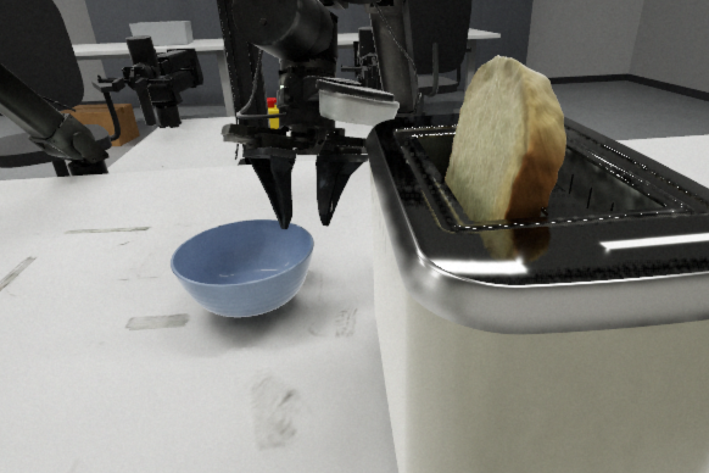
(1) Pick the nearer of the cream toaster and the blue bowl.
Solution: the cream toaster
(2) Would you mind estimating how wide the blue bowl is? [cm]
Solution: 12.6cm
